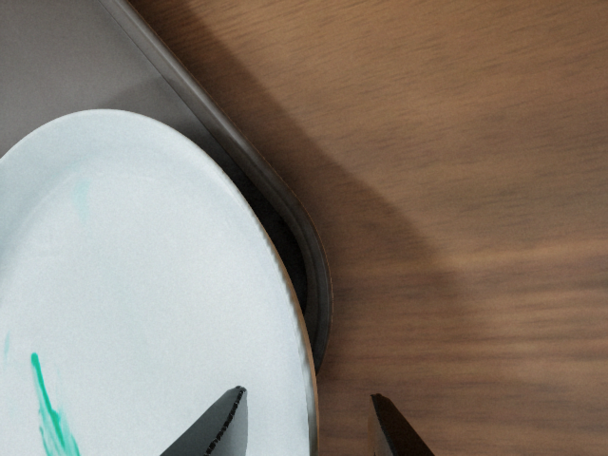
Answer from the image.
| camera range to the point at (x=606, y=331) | 10.2 cm. |
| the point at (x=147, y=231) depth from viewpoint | 13.7 cm. |
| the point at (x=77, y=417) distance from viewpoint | 14.4 cm. |
